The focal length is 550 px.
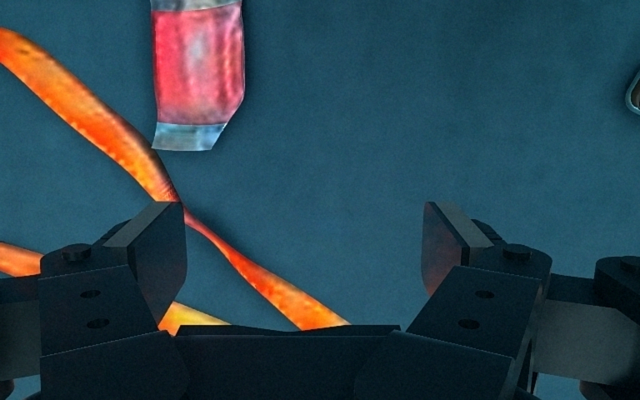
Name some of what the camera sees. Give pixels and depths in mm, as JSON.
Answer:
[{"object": "red wrapped candy packet", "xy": [182, 46], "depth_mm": 219}]

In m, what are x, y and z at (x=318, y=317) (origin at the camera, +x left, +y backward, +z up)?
(0.001, -0.264, -0.056)

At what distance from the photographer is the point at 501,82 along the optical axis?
236 mm

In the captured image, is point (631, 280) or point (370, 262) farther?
point (370, 262)

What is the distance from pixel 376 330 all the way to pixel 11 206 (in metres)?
0.229

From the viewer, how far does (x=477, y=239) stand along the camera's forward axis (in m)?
0.111

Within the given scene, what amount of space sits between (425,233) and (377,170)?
108 millimetres

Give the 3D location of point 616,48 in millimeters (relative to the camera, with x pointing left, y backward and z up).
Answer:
(-124, -232, 63)

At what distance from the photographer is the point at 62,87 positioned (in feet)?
0.771

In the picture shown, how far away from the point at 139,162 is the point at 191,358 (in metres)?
0.189

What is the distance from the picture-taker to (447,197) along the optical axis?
0.250m

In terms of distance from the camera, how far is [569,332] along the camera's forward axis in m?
0.094

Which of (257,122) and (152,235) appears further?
(257,122)

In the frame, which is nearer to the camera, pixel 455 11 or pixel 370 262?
pixel 455 11

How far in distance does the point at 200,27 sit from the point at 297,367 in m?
0.180

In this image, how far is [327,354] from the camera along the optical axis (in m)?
0.069

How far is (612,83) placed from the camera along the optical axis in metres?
0.236

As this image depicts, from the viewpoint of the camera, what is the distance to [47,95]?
235 mm
